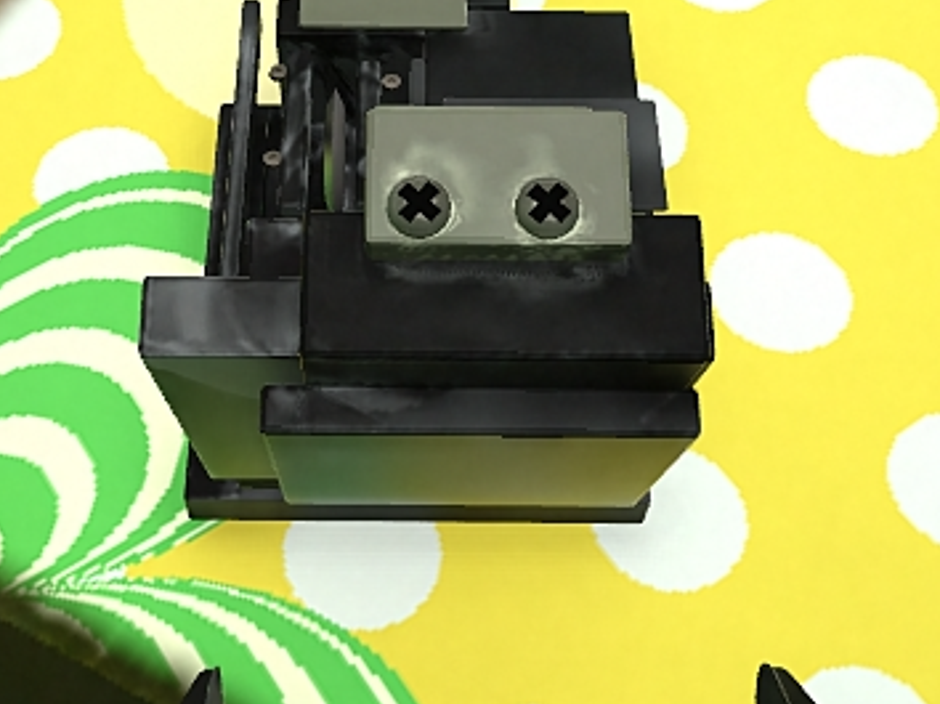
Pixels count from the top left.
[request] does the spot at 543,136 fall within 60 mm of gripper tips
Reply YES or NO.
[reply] YES
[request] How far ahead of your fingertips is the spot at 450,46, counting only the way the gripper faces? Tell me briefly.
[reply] The gripper's remaining advance to be level with the spot at 450,46 is 14.5 cm.
